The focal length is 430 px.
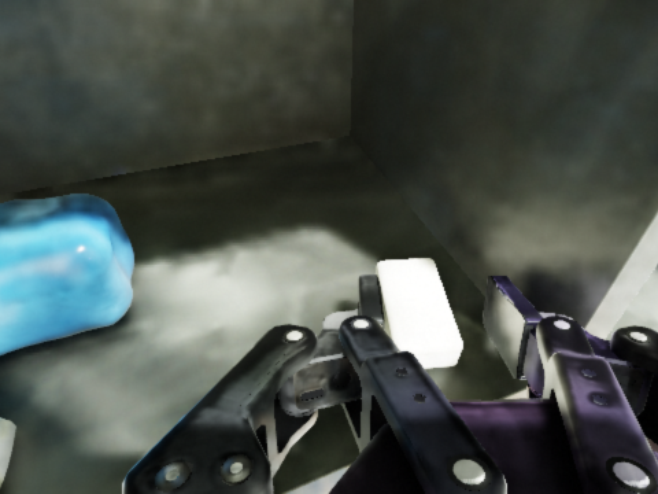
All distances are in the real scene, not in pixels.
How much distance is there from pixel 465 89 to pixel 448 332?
9.4cm

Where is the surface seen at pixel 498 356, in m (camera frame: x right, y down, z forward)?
(0.066, 0.042, 0.162)

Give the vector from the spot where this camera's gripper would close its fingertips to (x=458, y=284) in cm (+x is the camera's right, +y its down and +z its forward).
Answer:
(1.9, -0.2, 2.4)

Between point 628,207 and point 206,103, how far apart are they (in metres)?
0.22

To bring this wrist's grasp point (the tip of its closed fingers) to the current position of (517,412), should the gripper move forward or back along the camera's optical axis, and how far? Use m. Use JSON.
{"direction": "back", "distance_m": 0.078}

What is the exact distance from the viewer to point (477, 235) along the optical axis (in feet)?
0.59

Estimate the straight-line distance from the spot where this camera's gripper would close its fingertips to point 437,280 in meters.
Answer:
0.009

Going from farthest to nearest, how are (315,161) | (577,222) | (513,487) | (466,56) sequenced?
(315,161) → (466,56) → (577,222) → (513,487)

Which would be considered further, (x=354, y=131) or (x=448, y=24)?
(x=354, y=131)

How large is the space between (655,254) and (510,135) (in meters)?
0.06

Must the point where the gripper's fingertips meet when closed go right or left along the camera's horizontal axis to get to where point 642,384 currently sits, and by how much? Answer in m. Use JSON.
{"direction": "right", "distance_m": 0.044}

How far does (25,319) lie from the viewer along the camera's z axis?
147 millimetres

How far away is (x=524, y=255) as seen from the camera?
154mm

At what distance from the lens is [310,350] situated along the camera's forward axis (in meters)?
0.11

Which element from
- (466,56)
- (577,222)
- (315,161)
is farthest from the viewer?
(315,161)

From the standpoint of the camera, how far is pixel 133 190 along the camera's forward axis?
24.6 cm

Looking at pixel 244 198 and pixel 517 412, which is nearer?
pixel 517 412

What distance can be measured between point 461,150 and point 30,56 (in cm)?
20.2

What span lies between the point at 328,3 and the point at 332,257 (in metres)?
0.14

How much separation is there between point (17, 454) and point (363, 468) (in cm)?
12.4

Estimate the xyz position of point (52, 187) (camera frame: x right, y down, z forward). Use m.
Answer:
(-0.153, -0.033, 0.249)

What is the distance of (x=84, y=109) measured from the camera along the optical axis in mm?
230

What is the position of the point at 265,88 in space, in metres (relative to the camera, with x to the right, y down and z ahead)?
(-0.037, -0.093, 0.254)

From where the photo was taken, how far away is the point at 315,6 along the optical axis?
234mm

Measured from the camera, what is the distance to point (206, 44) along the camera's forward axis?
9.01 inches

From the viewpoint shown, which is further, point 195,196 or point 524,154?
point 195,196

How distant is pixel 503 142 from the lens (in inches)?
5.90
